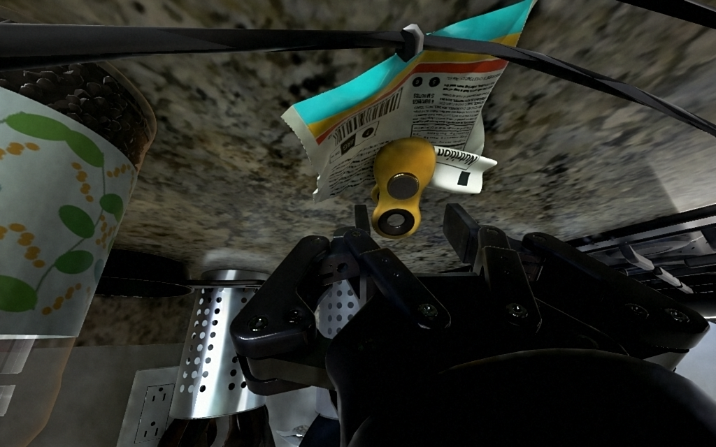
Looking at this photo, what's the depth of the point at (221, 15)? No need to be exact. It's about 9 cm away.
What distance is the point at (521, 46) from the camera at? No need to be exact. 10 cm, roughly.
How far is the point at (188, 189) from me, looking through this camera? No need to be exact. The point at (188, 189) sits about 18 cm away.
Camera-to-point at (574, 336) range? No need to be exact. 7 cm from the camera.
